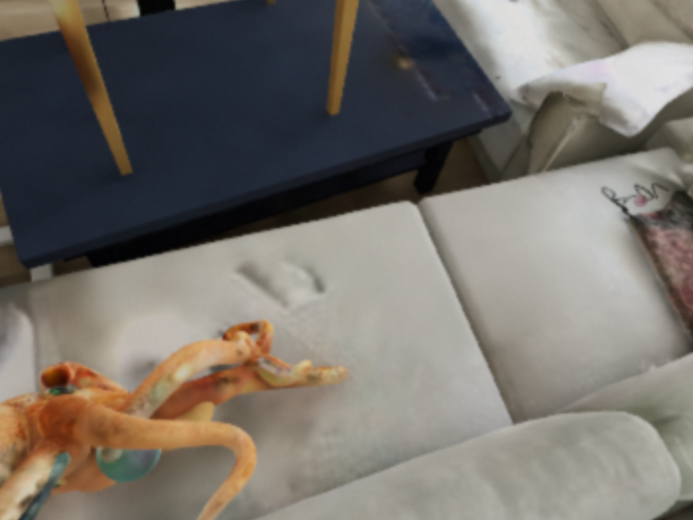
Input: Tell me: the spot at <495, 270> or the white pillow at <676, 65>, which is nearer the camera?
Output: spot at <495, 270>
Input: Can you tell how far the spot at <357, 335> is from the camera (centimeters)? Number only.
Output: 107.7
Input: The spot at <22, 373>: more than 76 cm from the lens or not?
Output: yes
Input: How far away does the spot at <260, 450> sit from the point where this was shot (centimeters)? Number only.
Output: 95.8
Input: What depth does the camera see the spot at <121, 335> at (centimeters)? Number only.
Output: 102.7
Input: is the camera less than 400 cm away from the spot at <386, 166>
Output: yes
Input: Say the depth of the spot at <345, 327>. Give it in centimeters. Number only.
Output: 108.0
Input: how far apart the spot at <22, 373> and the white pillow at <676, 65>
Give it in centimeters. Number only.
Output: 165.9
